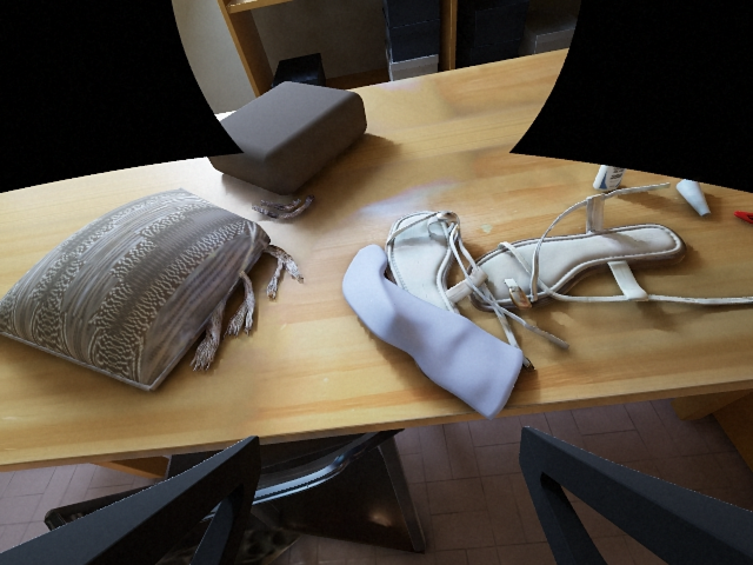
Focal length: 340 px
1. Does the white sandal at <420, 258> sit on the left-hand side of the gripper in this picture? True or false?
false
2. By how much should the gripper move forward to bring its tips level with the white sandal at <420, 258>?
33.4 cm
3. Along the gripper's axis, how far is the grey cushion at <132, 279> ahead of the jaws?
29.2 cm
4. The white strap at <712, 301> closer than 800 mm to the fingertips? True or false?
true
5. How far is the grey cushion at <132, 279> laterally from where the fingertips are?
left: 29.5 cm
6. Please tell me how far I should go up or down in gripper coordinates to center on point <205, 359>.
down: 9.4 cm
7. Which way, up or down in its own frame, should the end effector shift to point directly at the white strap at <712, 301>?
down
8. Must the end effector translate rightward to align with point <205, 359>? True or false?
false
